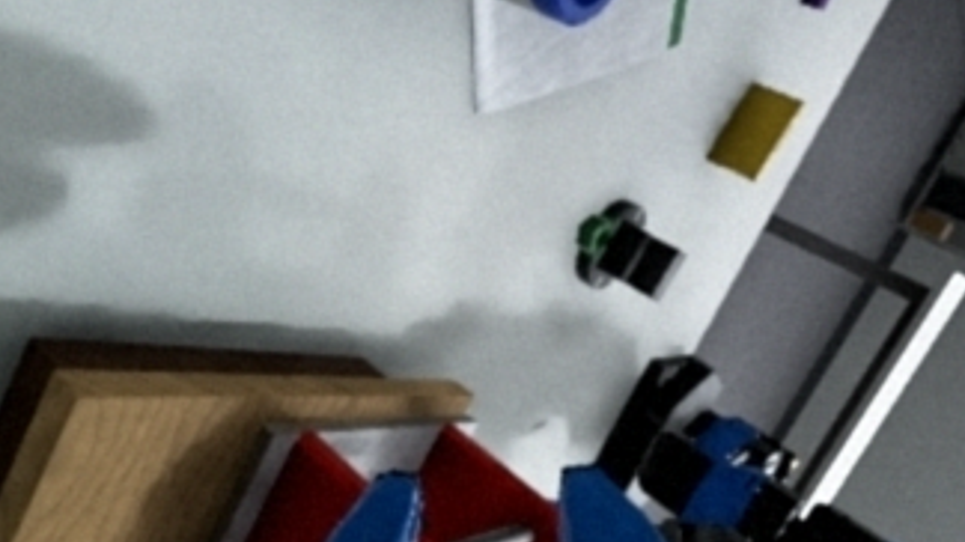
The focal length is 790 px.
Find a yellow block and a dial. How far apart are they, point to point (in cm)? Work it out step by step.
Yellow block: pixel (763, 108), depth ≈ 38.3 cm
Dial: pixel (626, 257), depth ≈ 33.6 cm
Offset in the image plane ≈ 10.6 cm
Depth offset = 38.3 - 33.6 = 4.7 cm
Distance = √(offset in the image plane² + depth offset²) = √(10.6² + 4.7²) = 11.6 cm
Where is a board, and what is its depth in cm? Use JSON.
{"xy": [108, 466], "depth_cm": 16.1}
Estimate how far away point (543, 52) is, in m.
0.24
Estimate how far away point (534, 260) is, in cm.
31.7
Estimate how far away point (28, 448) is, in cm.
15.4
